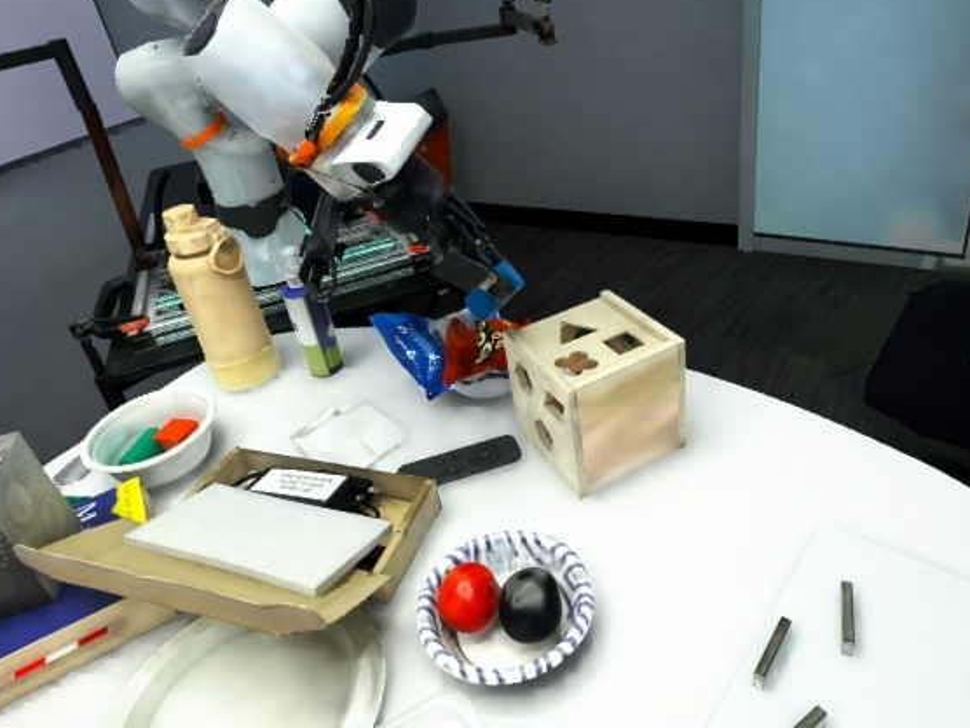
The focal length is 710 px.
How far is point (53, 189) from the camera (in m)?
1.886
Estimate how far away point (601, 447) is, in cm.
72.0
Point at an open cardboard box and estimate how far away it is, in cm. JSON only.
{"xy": [143, 571], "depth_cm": 62.6}
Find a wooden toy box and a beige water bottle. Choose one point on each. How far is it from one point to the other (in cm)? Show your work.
Wooden toy box: pixel (627, 402), depth ≈ 71.1 cm
Beige water bottle: pixel (227, 299), depth ≈ 93.9 cm
Gap across the image ≈ 50.5 cm
Depth gap = 93.9 - 71.1 = 22.8 cm
Distance = √(gap across the image² + depth gap²) = √(50.5² + 22.8²) = 55.4 cm
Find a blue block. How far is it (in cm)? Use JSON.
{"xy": [480, 299], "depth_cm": 71.7}
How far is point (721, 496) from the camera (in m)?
0.716
